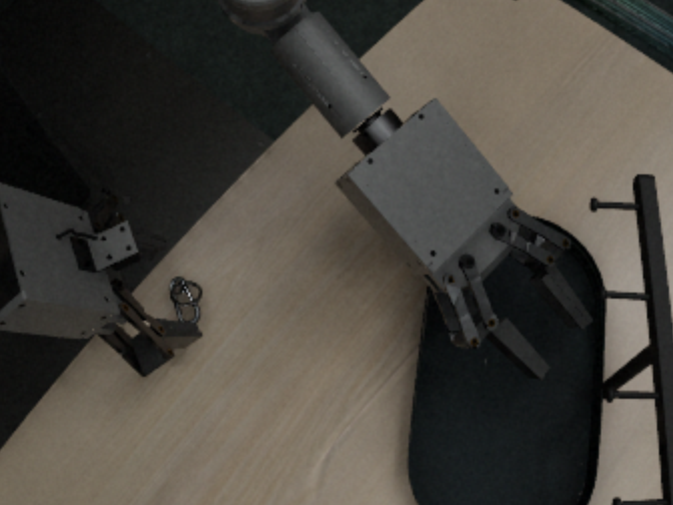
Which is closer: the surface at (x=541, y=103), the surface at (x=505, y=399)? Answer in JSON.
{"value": "surface at (x=505, y=399)"}

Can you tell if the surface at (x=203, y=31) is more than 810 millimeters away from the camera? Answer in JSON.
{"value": true}

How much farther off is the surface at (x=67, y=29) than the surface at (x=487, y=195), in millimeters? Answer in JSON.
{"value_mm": 551}

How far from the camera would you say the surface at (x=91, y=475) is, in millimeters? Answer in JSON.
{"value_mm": 616}

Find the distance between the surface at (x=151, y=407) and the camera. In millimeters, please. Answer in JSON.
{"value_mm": 635}

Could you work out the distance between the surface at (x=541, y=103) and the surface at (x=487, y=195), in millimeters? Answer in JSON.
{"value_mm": 241}

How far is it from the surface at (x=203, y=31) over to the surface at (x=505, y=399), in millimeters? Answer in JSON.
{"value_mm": 1226}

